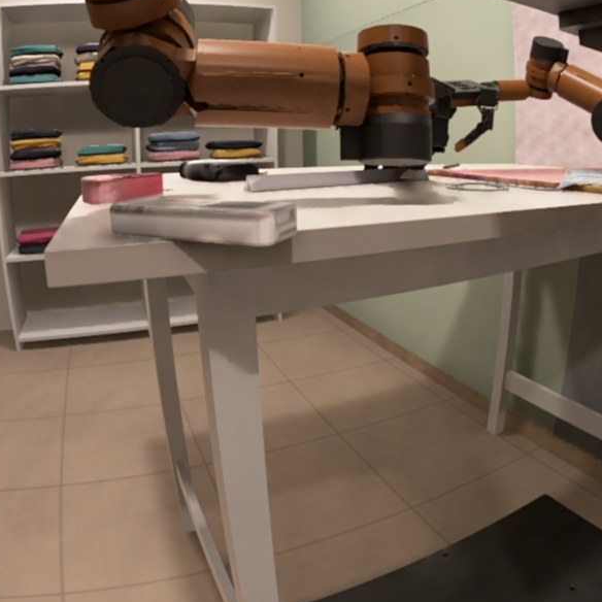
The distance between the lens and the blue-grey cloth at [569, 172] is 0.86 metres.
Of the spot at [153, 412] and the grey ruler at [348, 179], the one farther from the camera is the spot at [153, 412].
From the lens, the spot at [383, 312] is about 2.54 metres away.
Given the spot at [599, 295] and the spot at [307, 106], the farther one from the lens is the spot at [599, 295].
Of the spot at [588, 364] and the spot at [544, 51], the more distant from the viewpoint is the spot at [588, 364].
